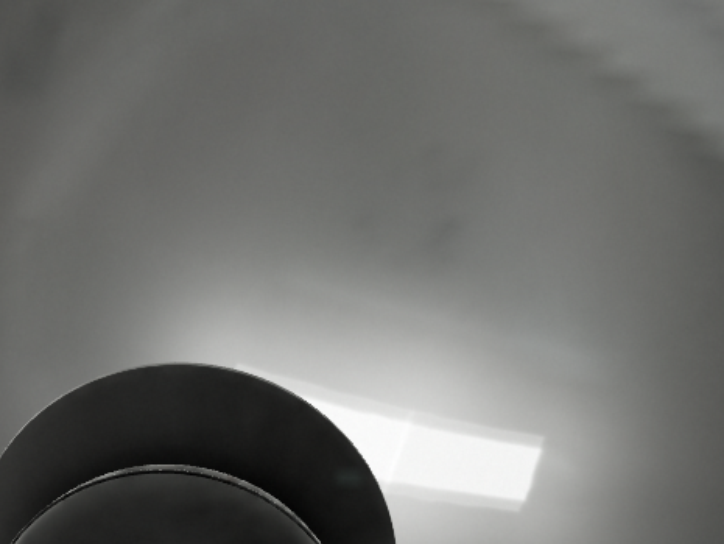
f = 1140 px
> Okay, pixel (16, 532) versus pixel (148, 513): which one's closer to the camera?
pixel (148, 513)
> Estimate the real-world distance between pixel (288, 469) and pixel (16, 532).
1.5 inches
> Pixel (94, 522) vs pixel (298, 476), which is nearer the lens?
pixel (94, 522)
